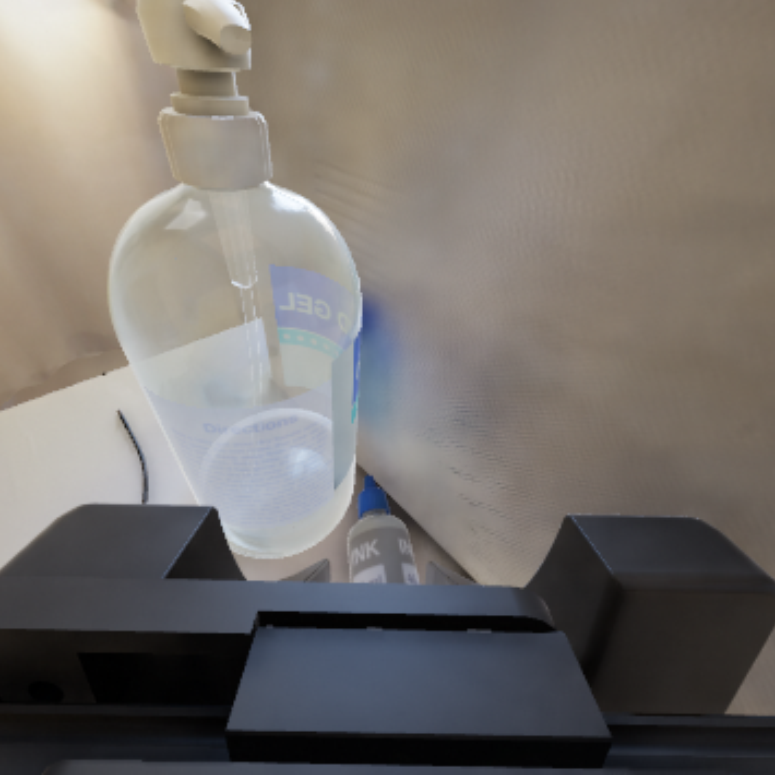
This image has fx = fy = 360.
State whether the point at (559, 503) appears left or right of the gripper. Right
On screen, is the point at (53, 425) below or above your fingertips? Above
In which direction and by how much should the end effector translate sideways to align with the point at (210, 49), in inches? 1.7 in to the left
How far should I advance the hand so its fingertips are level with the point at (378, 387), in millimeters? About 76 mm
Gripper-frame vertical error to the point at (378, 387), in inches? 1.7 in up
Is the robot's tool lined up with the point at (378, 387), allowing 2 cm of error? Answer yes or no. No
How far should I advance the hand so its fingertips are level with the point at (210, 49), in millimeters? About 9 mm
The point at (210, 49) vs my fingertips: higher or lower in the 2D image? Higher
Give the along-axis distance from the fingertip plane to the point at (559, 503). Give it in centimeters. About 0.6 cm
